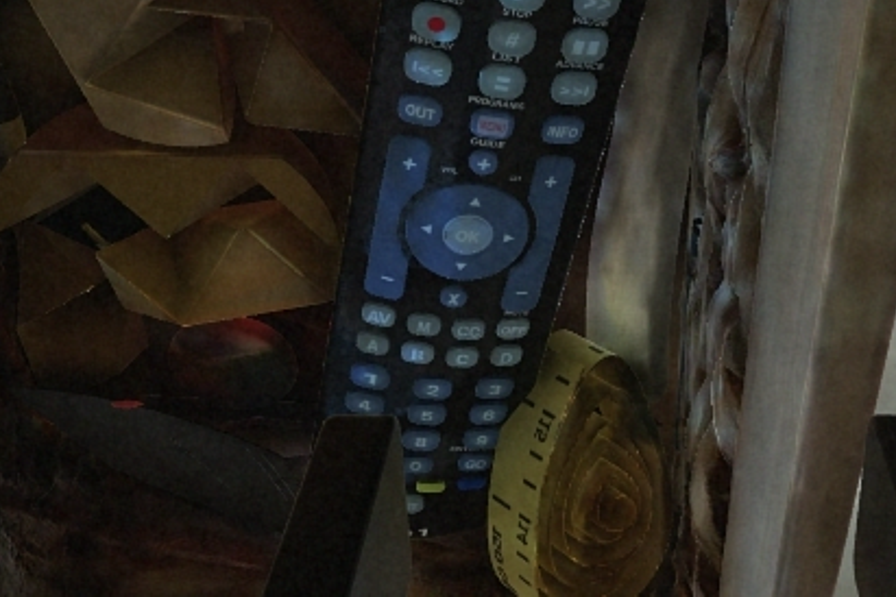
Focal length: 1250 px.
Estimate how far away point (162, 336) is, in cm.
31.8
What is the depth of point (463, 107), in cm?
23.9
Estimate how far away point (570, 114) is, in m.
0.244
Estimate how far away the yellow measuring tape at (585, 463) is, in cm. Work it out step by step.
Actual size: about 4.3 cm
Endpoints: (492, 463), (666, 463)
Size in pixels = 666 - 492 = 174 px
Distance from the camera = focal length * actual size / size in pixels = 1250 * 4.3 / 174 = 30.9 cm
